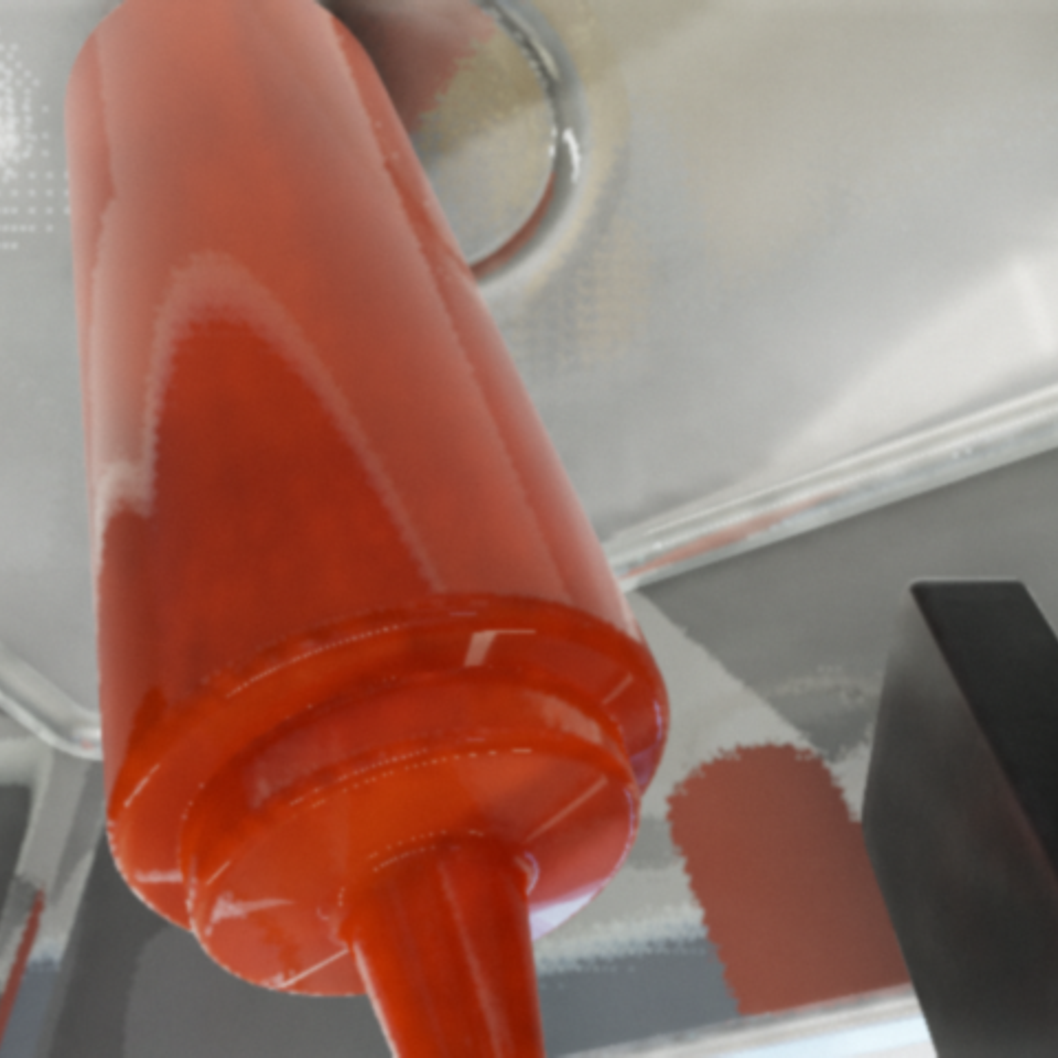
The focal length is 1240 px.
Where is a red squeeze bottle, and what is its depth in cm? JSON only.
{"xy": [327, 565], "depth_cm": 6.6}
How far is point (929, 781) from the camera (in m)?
0.070
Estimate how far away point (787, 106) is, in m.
0.135
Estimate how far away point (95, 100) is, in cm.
11.4
